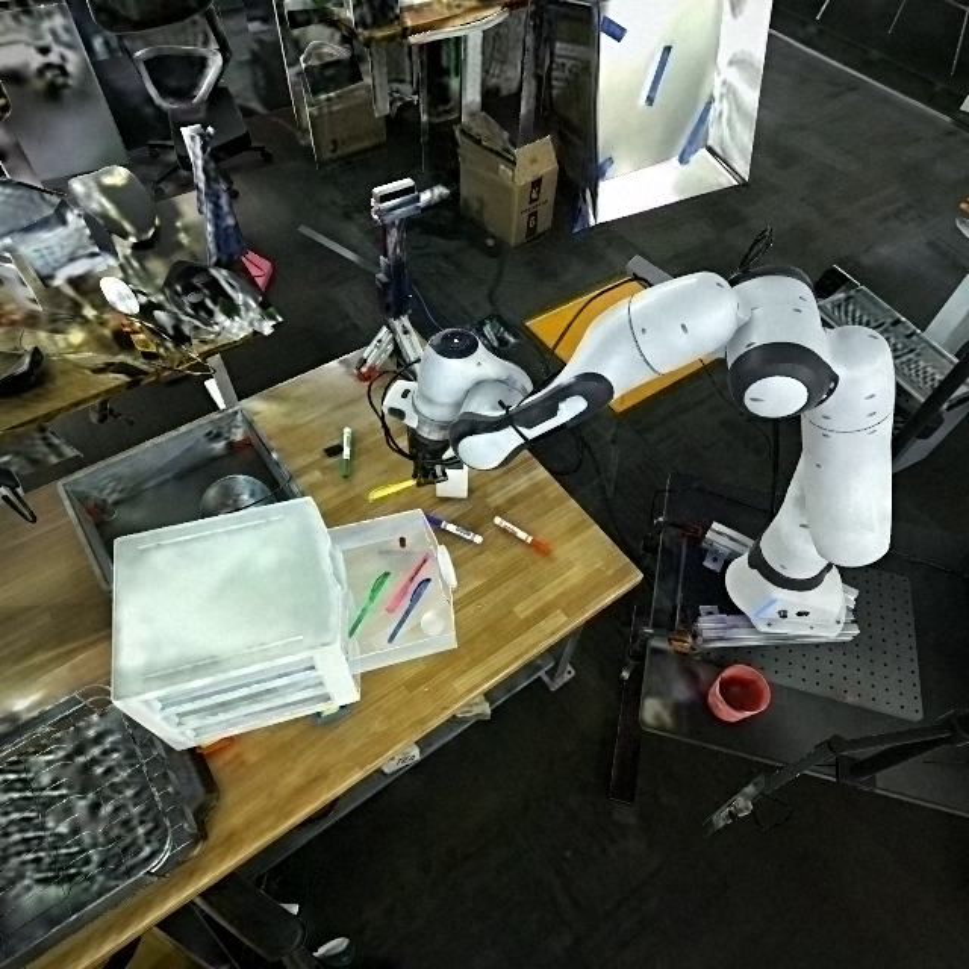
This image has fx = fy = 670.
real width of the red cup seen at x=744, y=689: 0.4 feet.
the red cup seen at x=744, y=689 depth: 4.0 feet.
